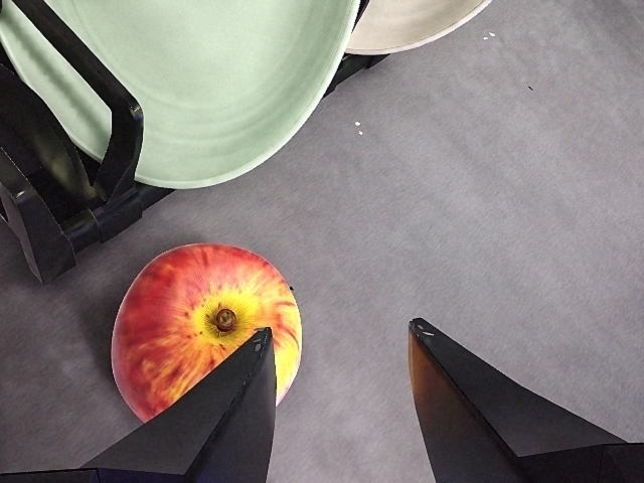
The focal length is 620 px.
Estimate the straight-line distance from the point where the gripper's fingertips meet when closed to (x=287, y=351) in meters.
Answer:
0.086

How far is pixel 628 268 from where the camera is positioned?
35.4 centimetres

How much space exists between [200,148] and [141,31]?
0.057m

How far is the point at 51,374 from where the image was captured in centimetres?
25.1

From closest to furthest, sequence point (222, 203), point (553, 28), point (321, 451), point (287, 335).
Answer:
1. point (287, 335)
2. point (321, 451)
3. point (222, 203)
4. point (553, 28)

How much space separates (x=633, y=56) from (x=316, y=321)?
0.312 m

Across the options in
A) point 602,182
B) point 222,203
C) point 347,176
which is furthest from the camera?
point 602,182

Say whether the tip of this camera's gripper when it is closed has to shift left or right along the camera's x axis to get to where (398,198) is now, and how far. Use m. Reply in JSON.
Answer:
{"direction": "right", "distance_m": 0.037}

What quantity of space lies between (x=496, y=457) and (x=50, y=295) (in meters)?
0.229

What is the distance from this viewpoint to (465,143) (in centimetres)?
36.0

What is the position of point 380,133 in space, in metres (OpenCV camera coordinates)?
(0.033, -0.060, 0.347)

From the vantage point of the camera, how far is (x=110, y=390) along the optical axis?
25.4 centimetres

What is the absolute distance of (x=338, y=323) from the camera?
0.961ft

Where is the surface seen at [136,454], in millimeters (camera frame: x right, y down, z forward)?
(-25, 28, 82)

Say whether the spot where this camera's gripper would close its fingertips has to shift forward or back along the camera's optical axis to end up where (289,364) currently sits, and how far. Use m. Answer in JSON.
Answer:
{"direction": "forward", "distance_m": 0.083}

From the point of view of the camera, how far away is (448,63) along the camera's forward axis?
383mm

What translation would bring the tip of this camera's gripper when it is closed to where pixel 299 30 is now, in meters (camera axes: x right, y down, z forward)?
(-0.012, -0.101, 0.096)

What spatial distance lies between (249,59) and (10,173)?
0.099m

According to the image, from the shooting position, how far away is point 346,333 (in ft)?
0.958

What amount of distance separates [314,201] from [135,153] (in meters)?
0.101

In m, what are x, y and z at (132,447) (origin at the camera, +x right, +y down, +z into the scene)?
(-0.026, 0.028, 0.084)

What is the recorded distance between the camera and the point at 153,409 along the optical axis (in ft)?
0.685

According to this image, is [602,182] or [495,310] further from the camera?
[602,182]

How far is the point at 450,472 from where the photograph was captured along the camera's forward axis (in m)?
0.102

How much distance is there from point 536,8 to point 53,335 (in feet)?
1.212

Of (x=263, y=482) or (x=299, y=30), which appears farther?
(x=299, y=30)
